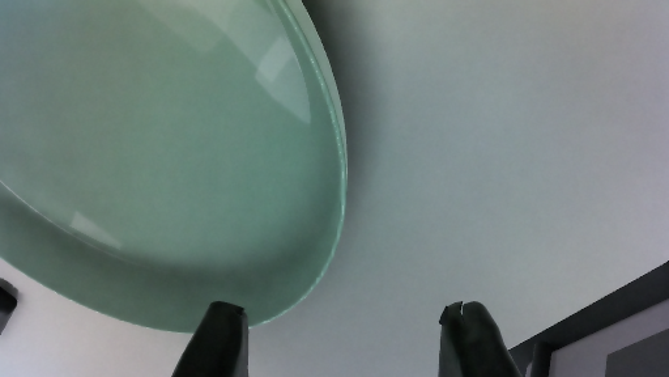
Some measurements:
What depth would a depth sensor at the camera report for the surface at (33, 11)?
211mm
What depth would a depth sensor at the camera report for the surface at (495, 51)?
168mm
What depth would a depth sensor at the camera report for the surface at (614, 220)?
185mm
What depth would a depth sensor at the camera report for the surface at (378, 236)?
221mm
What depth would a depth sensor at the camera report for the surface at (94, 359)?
344mm
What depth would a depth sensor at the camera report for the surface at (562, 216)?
190mm
